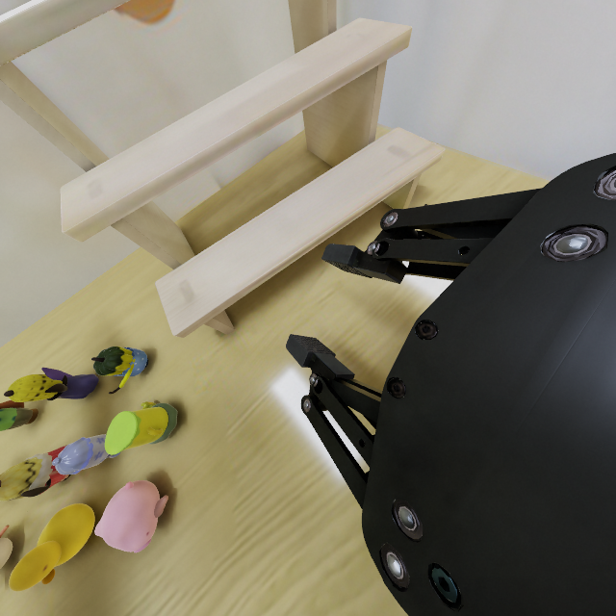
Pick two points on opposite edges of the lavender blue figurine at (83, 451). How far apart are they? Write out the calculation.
Real size ≈ 2.4 cm
Edges: (78, 439), (90, 466)
Size in pixels = √((90 − 78)² + (466 − 439)²) = 30 px
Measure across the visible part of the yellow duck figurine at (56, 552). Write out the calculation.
Real size ≈ 2.7 cm
Edges: (38, 539), (67, 560)
Size in pixels = √((67 − 38)² + (560 − 539)²) = 36 px
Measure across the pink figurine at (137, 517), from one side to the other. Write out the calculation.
Real size ≈ 3.7 cm
Edges: (108, 503), (155, 526)
Size in pixels = √((155 − 108)² + (526 − 503)²) = 52 px
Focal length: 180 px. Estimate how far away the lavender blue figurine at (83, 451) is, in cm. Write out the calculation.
Distance from the camera = focal length × real size / size in pixels = 180 × 2.4 / 30 = 14.4 cm
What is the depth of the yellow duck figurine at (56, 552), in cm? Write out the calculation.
Distance from the camera = focal length × real size / size in pixels = 180 × 2.7 / 36 = 13.5 cm
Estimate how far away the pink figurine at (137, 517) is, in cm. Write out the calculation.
Distance from the camera = focal length × real size / size in pixels = 180 × 3.7 / 52 = 12.8 cm
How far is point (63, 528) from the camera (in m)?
0.14
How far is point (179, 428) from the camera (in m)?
0.17
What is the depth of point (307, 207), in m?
0.17
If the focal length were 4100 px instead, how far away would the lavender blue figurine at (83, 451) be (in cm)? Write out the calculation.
Distance from the camera = focal length × real size / size in pixels = 4100 × 2.4 / 30 = 328.0 cm
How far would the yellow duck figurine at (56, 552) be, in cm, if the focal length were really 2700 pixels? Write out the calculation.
Distance from the camera = focal length × real size / size in pixels = 2700 × 2.7 / 36 = 202.5 cm
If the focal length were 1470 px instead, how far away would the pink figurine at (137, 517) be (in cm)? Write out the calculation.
Distance from the camera = focal length × real size / size in pixels = 1470 × 3.7 / 52 = 104.6 cm
